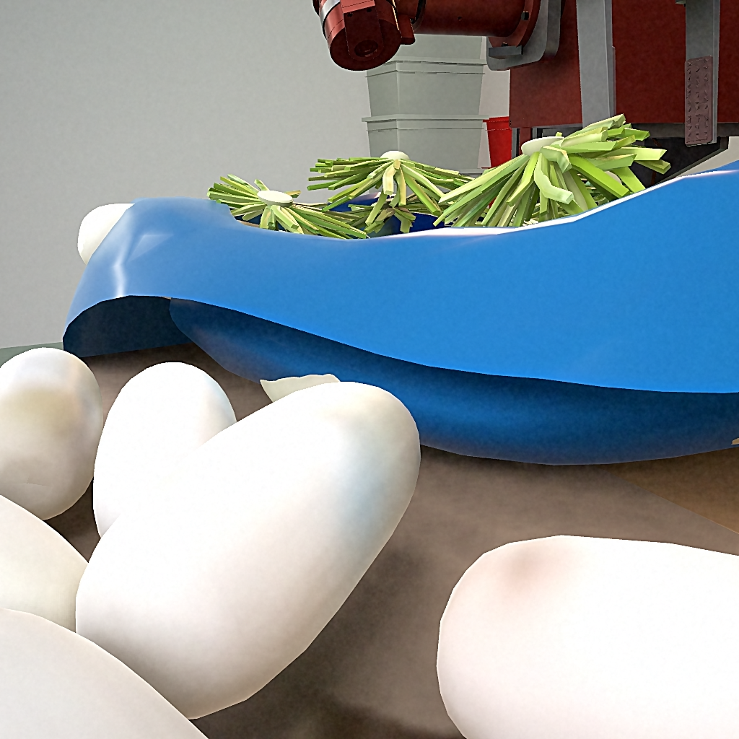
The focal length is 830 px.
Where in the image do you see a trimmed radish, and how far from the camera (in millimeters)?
[297,473], 179 millimeters

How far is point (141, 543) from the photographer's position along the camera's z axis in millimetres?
152

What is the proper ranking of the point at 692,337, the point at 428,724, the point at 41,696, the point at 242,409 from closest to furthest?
the point at 41,696 < the point at 428,724 < the point at 692,337 < the point at 242,409

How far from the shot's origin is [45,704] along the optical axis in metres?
0.100

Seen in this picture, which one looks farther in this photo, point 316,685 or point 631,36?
point 631,36

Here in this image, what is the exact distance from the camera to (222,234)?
39.3cm

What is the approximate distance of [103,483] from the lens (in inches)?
9.68

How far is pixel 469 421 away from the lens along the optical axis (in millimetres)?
295

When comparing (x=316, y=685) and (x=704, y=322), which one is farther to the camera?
(x=704, y=322)

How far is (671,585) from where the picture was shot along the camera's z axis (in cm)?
14.2

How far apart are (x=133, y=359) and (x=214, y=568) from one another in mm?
415

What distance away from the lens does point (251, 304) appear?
32.0cm

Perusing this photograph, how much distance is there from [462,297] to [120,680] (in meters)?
0.208

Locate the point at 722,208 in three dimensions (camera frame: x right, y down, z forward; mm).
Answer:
(125, -57, 294)

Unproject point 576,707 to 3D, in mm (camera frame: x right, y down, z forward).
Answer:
(34, 56, 137)

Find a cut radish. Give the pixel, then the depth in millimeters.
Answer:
(551, 164), 394 millimeters

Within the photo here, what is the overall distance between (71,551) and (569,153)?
295 mm

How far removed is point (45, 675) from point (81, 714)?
0.011 metres

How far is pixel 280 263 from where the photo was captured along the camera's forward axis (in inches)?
13.80
